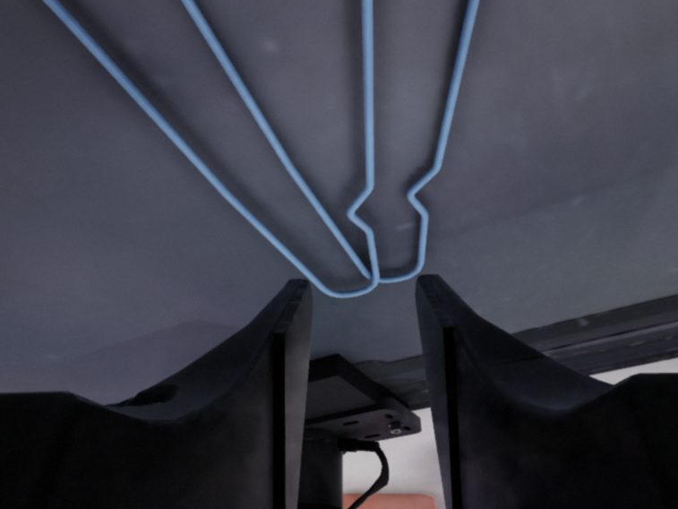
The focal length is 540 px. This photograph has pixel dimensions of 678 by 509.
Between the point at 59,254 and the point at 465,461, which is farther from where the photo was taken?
the point at 59,254

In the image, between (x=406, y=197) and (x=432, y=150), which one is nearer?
(x=432, y=150)

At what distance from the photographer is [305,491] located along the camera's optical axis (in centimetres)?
44.5

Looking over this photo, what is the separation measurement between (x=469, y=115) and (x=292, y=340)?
0.147m

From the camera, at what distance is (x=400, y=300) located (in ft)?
1.135

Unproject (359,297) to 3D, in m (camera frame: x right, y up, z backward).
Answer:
(0.013, -0.027, -0.343)

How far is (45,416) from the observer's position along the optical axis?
1.48 inches

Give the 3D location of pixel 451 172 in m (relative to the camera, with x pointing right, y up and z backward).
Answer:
(0.054, 0.039, -0.252)

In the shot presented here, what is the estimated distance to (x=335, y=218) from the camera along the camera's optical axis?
11.02 inches

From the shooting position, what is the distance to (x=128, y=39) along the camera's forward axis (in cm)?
19.7

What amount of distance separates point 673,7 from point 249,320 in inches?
11.33

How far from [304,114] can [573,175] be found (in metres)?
0.132

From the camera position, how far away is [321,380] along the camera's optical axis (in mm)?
404

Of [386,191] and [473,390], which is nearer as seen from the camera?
[473,390]

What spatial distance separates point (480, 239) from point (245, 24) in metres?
0.169

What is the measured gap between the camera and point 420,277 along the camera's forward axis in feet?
0.476

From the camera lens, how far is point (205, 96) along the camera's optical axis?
218 millimetres
